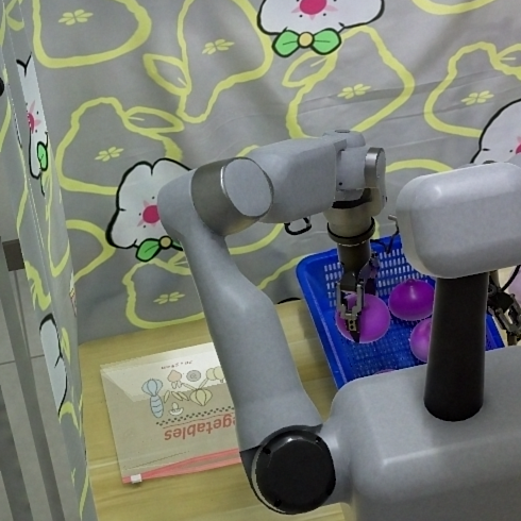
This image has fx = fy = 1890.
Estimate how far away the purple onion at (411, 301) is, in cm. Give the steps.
True size ≈ 6.6 cm
Endpoints: (411, 278), (411, 320)
Size in pixels = 320 - 278 = 42 px
Depth = focal length * true size / size in pixels = 1890 * 6.6 / 42 = 297.0 cm
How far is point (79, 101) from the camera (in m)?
2.708
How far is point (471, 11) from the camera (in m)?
2.845
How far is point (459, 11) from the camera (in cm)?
283.6
